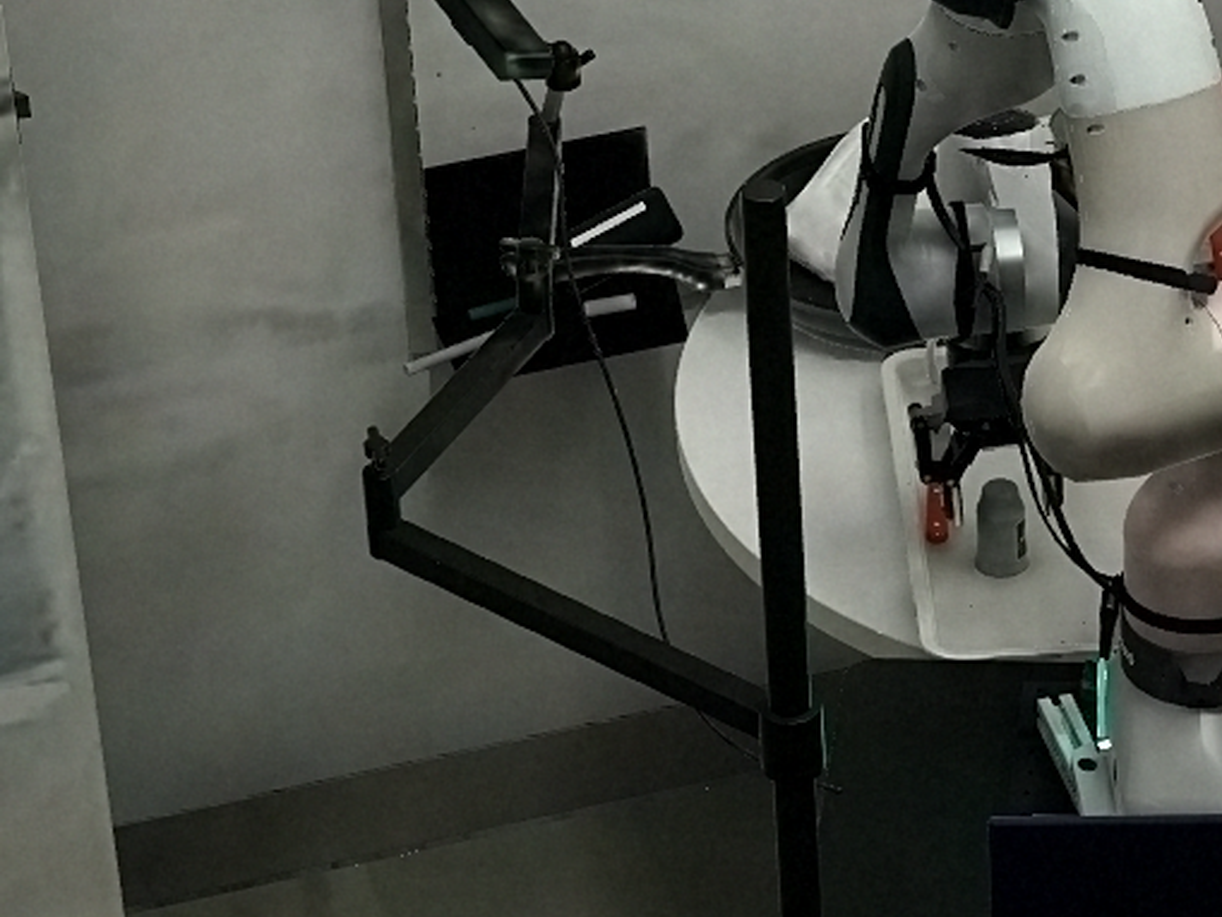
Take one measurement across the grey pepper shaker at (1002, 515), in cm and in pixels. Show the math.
Actual size ≈ 7.9 cm
Edges: (1002, 477), (1002, 577)
Size in pixels = 577 - 477 = 100 px
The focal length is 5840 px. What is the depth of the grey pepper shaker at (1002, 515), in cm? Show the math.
Depth = focal length × actual size / size in pixels = 5840 × 7.9 / 100 = 461.4 cm
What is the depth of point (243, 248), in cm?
507.8
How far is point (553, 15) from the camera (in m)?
5.04
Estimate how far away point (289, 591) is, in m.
5.28
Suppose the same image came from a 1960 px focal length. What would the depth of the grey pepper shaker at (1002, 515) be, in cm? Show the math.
Depth = focal length × actual size / size in pixels = 1960 × 7.9 / 100 = 154.8 cm
